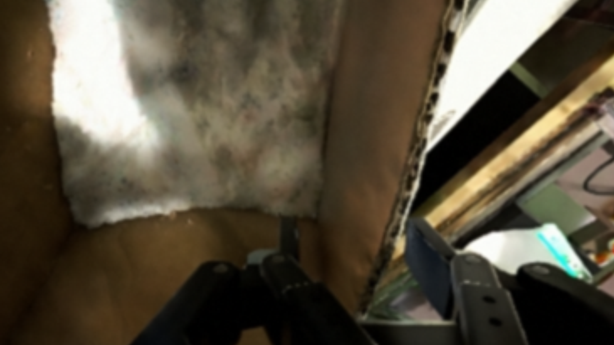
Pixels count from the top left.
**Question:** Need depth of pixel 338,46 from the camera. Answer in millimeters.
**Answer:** Somewhere near 200 millimetres.

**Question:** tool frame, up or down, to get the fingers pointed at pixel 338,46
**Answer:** It's up.

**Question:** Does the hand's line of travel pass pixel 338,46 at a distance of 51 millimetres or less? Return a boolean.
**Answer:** false

